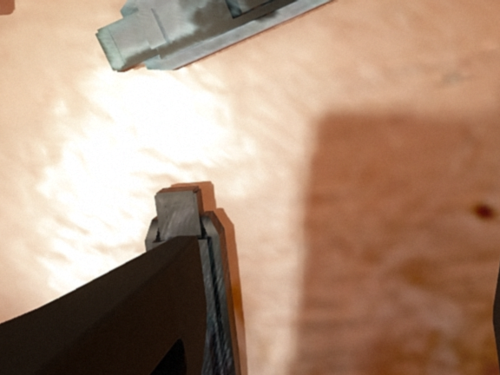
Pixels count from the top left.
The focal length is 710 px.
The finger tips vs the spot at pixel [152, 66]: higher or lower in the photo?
Lower.
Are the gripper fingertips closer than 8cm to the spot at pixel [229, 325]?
Yes.
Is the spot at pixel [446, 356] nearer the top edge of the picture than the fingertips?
No.
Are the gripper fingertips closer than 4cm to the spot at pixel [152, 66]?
No.
